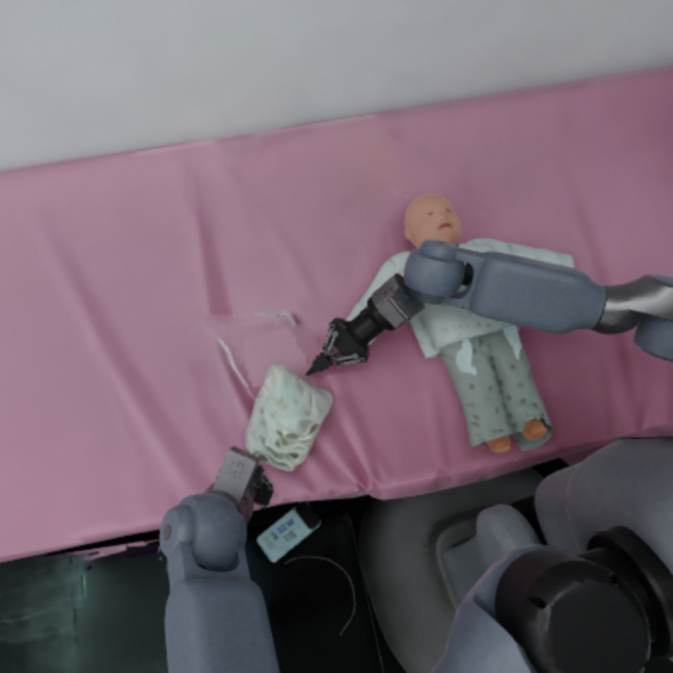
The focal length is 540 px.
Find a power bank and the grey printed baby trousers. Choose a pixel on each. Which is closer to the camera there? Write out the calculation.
Power bank: at (300, 527), depth ≈ 123.8 cm
Grey printed baby trousers: at (488, 394), depth ≈ 95.7 cm
Compare the depths: 95.7 < 123.8
Answer: grey printed baby trousers
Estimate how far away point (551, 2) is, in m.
1.024
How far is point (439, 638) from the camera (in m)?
1.302
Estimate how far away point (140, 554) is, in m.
1.626
